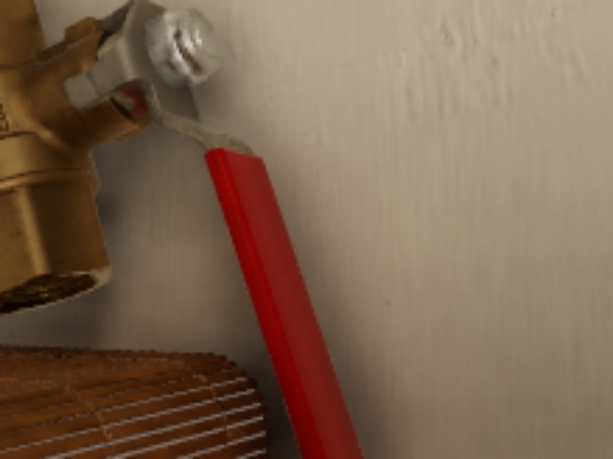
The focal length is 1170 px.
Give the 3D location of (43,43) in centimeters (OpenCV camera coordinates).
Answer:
(-4.8, -3.4, 21.0)

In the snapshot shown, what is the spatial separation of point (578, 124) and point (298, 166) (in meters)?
0.047

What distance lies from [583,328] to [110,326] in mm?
90

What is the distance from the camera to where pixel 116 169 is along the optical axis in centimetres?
21.5

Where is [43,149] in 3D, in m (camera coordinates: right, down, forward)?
(-0.045, -0.014, 0.197)

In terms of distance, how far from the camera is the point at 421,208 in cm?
18.2

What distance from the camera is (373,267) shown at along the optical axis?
187 millimetres

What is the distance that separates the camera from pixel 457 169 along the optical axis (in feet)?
0.586

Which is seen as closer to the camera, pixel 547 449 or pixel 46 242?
pixel 547 449

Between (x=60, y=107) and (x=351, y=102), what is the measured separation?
0.049m

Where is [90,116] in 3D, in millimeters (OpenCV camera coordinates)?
(-36, -19, 194)

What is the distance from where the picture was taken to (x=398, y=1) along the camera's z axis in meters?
0.183

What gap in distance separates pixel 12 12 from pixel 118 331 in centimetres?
6.1

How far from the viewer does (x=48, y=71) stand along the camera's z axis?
19.7cm

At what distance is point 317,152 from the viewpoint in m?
0.192

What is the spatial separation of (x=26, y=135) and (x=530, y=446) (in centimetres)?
9.6

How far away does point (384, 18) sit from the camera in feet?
0.605

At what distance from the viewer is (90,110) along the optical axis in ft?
0.636
